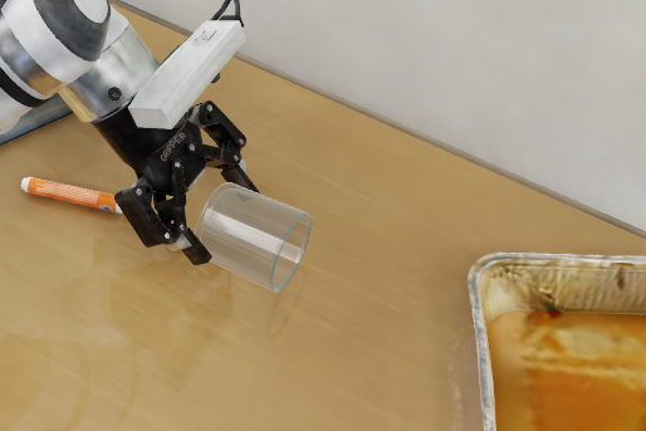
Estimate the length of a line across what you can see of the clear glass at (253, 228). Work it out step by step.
Actual size ≈ 7.8 cm
Edge pixels: (234, 272), (268, 197)
Size in the image = √((268 − 234)² + (272 − 197)²) = 82 px
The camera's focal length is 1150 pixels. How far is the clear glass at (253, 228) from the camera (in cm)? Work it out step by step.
Depth = focal length × actual size / size in the image = 1150 × 7.8 / 82 = 109.4 cm
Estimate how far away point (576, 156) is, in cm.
121.2
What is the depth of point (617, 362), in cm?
109.0
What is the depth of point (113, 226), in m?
1.141
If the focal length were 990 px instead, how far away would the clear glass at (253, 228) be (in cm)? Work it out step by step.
Depth = focal length × actual size / size in the image = 990 × 7.8 / 82 = 94.2 cm
